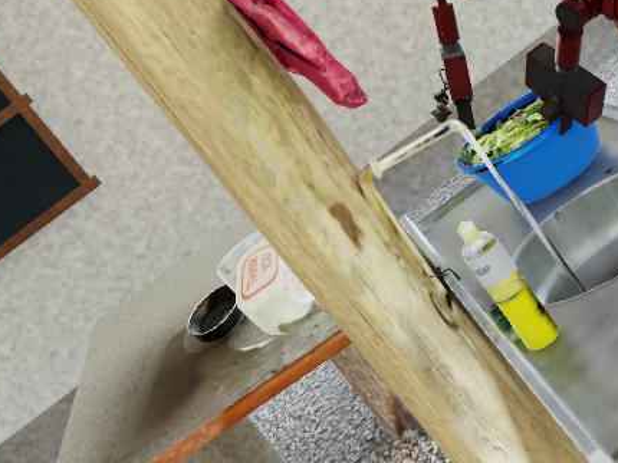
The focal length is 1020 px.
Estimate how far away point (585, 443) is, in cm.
116.4
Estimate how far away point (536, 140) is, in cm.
191.0
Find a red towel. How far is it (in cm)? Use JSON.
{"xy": [289, 35], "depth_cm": 165.6}
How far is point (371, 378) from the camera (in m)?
3.105
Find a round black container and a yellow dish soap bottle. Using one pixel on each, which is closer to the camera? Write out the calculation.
Round black container: pixel (222, 304), depth ≈ 280.5 cm
Yellow dish soap bottle: pixel (489, 252), depth ≈ 146.7 cm
Comparison: 146.7 < 280.5
Closer to the camera: yellow dish soap bottle
